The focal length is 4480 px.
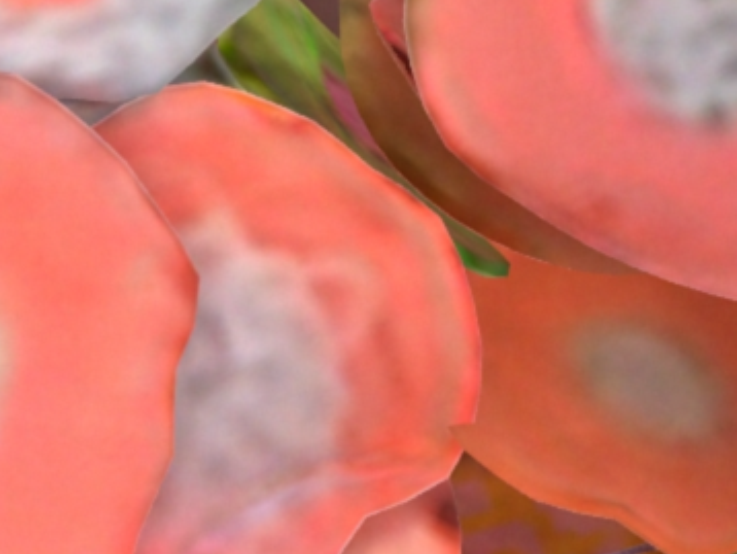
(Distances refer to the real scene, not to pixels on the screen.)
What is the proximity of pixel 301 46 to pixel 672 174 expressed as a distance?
6.4 centimetres

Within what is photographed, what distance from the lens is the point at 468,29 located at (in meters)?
0.54

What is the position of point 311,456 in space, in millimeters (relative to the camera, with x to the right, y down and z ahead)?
(-7, 22, 547)

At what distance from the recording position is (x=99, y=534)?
0.54 meters

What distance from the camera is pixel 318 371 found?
0.55 meters

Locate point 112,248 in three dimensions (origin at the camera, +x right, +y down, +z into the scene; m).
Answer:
(-0.031, -0.004, 0.547)

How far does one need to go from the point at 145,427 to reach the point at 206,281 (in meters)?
0.02

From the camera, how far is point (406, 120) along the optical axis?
22.37 inches

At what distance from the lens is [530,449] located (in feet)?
1.79

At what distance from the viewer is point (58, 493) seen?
543 millimetres

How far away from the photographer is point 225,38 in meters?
0.56

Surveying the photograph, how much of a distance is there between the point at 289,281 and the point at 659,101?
5.0cm

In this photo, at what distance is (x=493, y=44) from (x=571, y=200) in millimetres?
22

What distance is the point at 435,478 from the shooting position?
21.52 inches

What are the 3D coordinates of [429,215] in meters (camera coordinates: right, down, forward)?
(0.007, -0.007, 0.543)

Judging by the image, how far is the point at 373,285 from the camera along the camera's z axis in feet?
1.79
